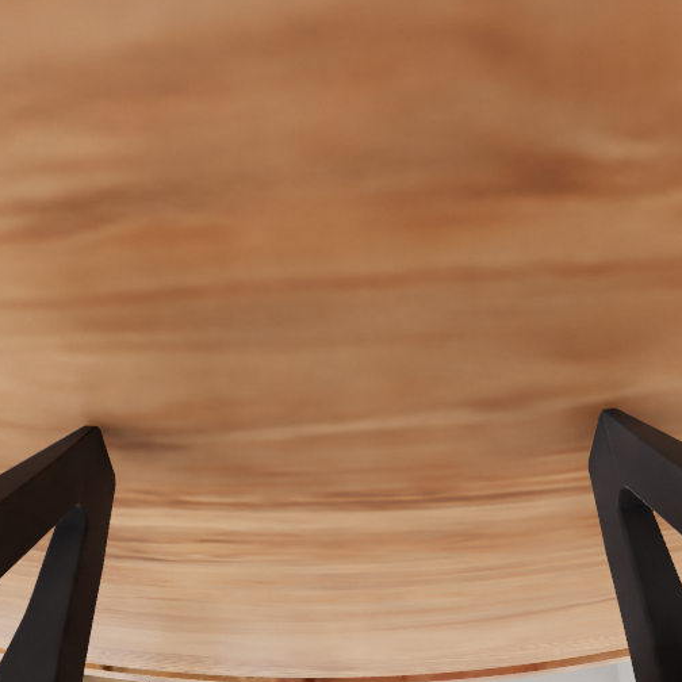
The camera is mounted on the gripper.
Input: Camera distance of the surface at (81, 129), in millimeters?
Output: 64 millimeters
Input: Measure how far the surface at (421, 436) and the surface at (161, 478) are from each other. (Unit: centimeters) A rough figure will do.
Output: 5 centimeters
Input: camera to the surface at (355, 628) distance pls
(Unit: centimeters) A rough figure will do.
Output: 22 centimeters
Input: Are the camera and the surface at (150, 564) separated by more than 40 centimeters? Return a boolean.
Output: false
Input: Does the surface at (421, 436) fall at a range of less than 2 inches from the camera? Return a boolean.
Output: false
